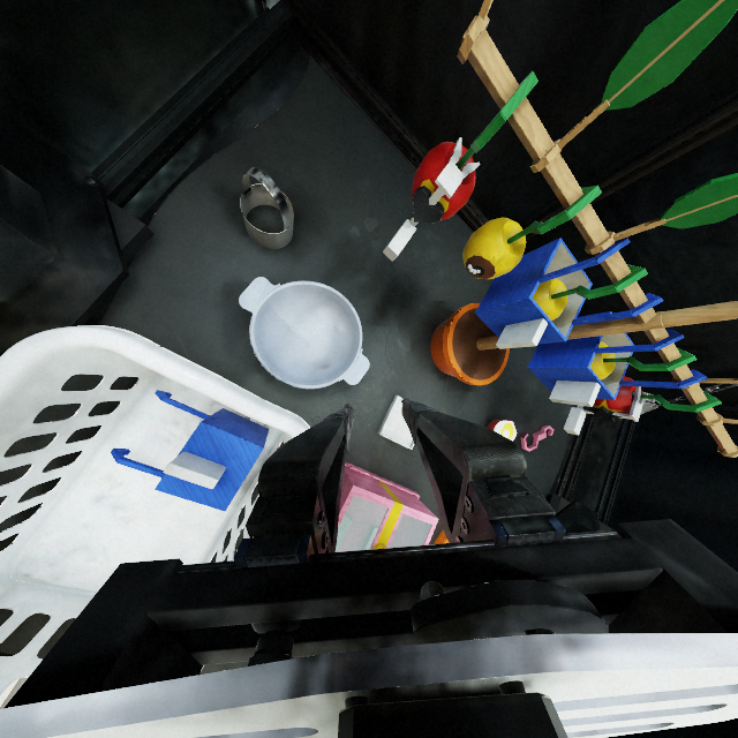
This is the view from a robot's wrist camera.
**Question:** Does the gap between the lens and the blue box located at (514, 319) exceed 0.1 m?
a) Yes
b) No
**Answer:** a

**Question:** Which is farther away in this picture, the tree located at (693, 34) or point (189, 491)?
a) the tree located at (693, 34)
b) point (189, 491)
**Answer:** b

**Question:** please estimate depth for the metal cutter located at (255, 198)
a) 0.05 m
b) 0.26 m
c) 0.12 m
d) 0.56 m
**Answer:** b

